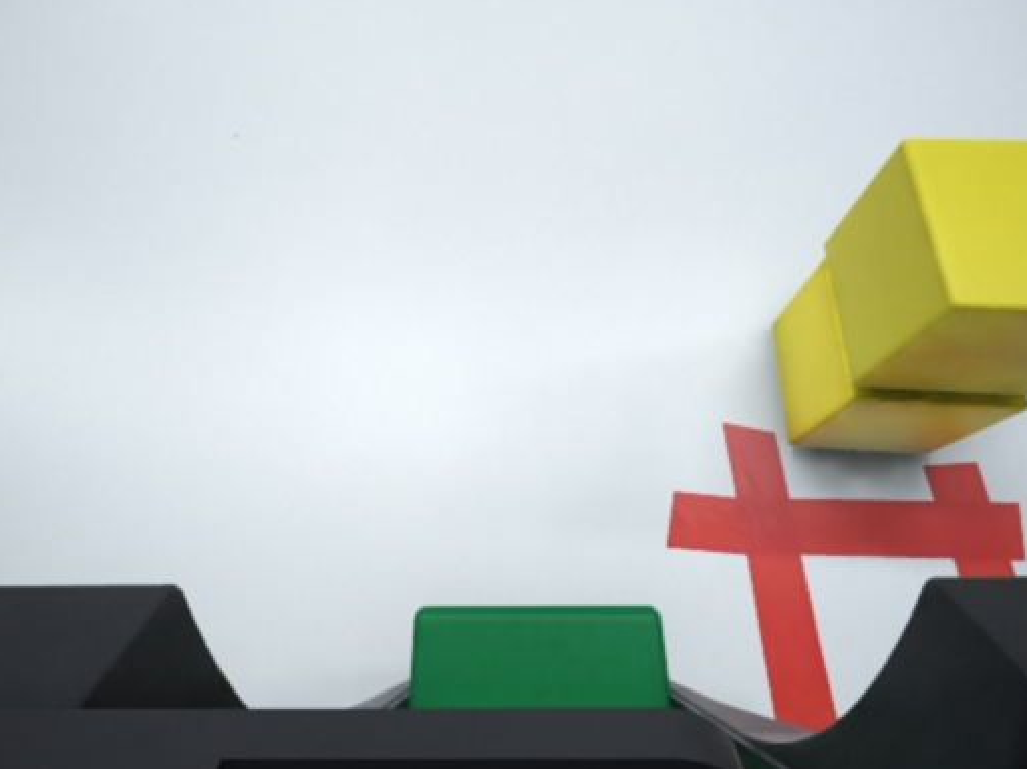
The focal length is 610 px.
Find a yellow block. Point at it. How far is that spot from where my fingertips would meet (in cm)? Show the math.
Where the fingertips would meet: pixel (532, 691), depth ~ 14.2 cm
Yellow block: pixel (927, 264), depth ~ 14.3 cm
Ahead = object depth - fingertip depth = 14.3 - 14.2 = 0.1 cm
Right of the fingertips ~ 9.2 cm
Down from the fingertips ~ -9.9 cm
Distance = sqrt(ahead**2 + right**2 + down**2) = sqrt(0.1**2 + 9.2**2 + (-9.9)**2) = 13.5 cm
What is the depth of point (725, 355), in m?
0.24
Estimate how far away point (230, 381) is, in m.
0.24
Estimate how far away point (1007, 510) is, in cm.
20.6
